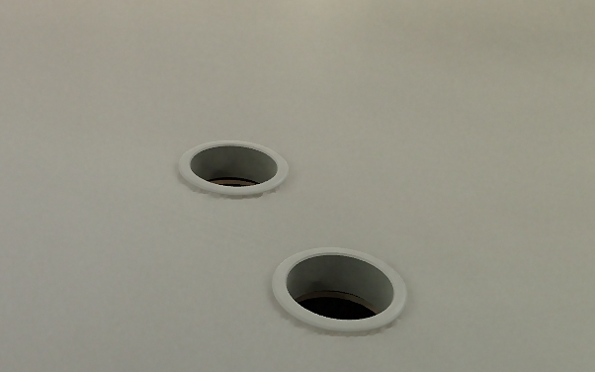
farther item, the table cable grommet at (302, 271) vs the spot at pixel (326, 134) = The spot at pixel (326, 134)
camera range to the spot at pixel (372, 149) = 20 in
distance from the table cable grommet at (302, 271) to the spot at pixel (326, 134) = 6 in
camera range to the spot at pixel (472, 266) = 16 in
